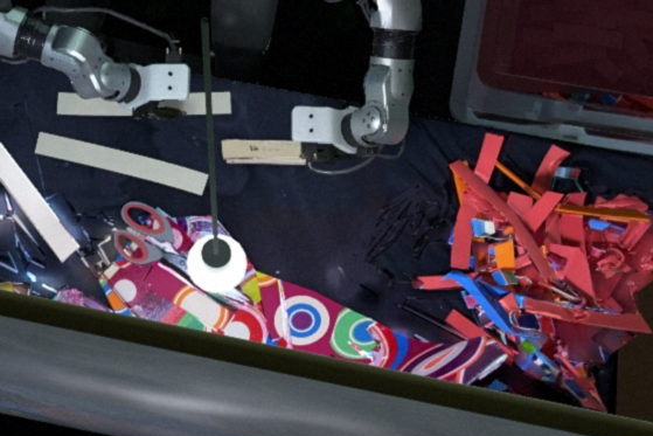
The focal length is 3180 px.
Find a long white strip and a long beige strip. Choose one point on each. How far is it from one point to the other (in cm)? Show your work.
Long white strip: pixel (18, 181), depth ≈ 451.1 cm
Long beige strip: pixel (126, 164), depth ≈ 452.7 cm
Gap in the image plane ≈ 15.5 cm
Depth gap = 452.7 - 451.1 = 1.6 cm
Total distance = sqrt(gap in the image plane^2 + depth gap^2) = sqrt(15.5^2 + 1.6^2) = 15.6 cm
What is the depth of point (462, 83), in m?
4.82
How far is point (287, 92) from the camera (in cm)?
456.2
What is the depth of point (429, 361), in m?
4.38
